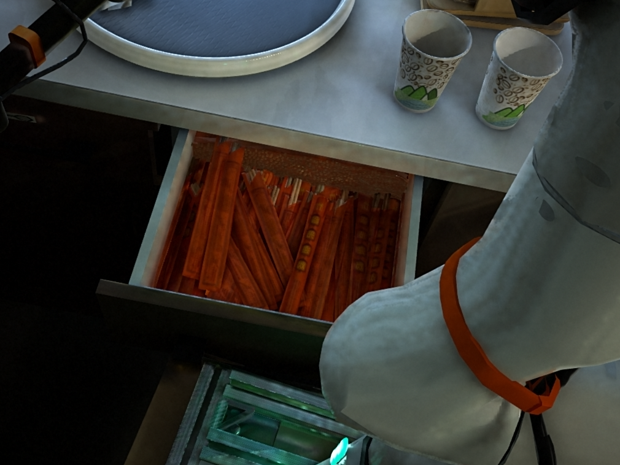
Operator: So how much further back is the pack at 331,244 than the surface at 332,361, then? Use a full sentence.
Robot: The depth of the pack at 331,244 minus the depth of the surface at 332,361 comes out to 51.9 cm.
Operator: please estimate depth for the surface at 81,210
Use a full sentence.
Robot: The photo places the surface at 81,210 at a depth of 117.3 cm.
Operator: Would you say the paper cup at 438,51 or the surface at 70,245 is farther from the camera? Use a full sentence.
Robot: Ranking the paper cup at 438,51 and the surface at 70,245 by depth, the farther comes out as the surface at 70,245.
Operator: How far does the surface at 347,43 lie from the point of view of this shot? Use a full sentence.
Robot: In camera coordinates, the surface at 347,43 has a depth of 101.5 cm.
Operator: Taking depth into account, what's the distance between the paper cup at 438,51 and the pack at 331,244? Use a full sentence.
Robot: The Euclidean distance from the paper cup at 438,51 to the pack at 331,244 measures 30.0 cm.
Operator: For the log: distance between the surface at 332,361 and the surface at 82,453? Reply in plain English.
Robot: Straight-line distance, the surface at 332,361 to the surface at 82,453: 121.2 cm.
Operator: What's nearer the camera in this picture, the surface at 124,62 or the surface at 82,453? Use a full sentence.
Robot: The nearer to the camera, of the surface at 124,62 and the surface at 82,453, is the surface at 124,62.
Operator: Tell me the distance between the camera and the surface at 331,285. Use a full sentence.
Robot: Measured from the camera, the surface at 331,285 is 96.3 cm away.
